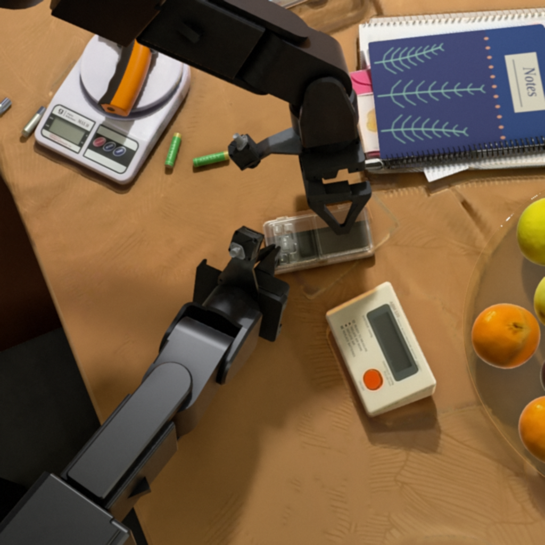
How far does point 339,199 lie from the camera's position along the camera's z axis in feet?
3.323

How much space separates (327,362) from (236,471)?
0.156m

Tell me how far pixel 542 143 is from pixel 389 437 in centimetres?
38.4

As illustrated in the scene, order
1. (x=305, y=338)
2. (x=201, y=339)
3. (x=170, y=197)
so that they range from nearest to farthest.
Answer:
1. (x=201, y=339)
2. (x=305, y=338)
3. (x=170, y=197)

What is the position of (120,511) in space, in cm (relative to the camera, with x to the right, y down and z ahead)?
(-14.1, 22.1, 90.4)

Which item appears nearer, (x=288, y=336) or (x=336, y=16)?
(x=288, y=336)

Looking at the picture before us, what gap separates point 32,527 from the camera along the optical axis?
84.7cm

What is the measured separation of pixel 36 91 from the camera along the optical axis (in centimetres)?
123.3

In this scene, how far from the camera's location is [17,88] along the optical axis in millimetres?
1237

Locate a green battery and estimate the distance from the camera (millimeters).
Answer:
(215, 158), 1171 millimeters

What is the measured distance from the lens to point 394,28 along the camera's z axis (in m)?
1.203

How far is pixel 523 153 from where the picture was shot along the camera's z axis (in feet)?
3.696

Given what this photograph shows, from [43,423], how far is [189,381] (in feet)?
2.467

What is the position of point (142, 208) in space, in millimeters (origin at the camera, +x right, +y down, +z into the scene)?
(-156, -76, 1169)

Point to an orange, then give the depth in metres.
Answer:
(506, 344), 1.015 metres

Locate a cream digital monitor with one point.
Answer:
(369, 318)

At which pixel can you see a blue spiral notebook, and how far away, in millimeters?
(415,84), 1147 millimeters

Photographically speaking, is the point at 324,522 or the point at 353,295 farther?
the point at 353,295

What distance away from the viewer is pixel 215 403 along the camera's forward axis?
108.5 centimetres

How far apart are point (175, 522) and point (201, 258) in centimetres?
30.1

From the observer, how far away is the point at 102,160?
3.857 feet
